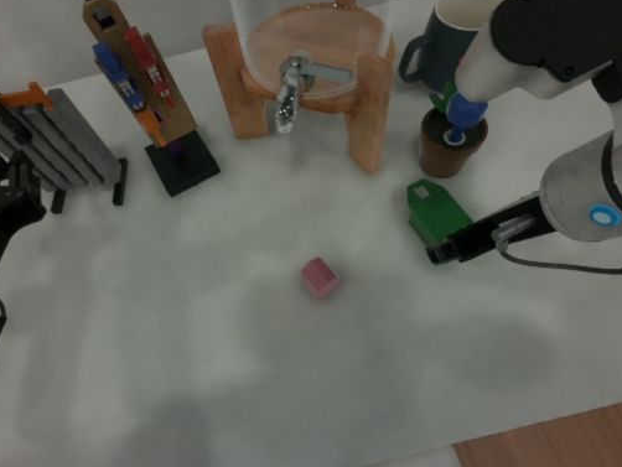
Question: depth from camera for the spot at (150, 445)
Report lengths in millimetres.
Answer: I'd say 313 millimeters.

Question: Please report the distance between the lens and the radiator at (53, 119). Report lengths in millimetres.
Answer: Roughly 358 millimeters.

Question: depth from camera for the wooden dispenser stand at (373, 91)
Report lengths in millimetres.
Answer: The wooden dispenser stand at (373, 91) sits about 350 millimeters away.

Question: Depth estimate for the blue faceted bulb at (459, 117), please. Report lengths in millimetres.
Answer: Its depth is about 368 millimeters.

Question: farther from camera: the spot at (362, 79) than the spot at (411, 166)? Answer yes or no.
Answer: No

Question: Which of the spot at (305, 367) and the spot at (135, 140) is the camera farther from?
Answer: The spot at (135, 140) is deeper.

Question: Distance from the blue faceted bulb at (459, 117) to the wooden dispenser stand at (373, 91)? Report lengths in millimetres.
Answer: About 87 millimeters.

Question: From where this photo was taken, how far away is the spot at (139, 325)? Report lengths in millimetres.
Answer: That's 372 millimeters.

